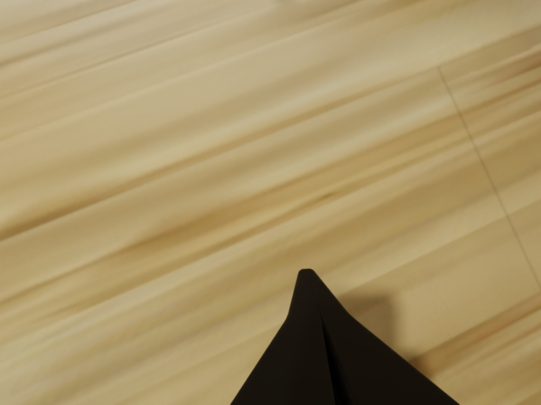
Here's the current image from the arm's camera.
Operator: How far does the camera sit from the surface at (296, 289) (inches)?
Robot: 4.0 in
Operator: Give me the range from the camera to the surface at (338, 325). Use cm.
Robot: 8.1 cm
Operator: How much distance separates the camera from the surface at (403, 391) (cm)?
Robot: 6.0 cm
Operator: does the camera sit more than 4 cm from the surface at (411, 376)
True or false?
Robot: true
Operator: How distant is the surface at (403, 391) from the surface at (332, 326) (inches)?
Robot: 0.9 in
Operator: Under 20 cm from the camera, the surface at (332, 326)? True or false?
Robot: true
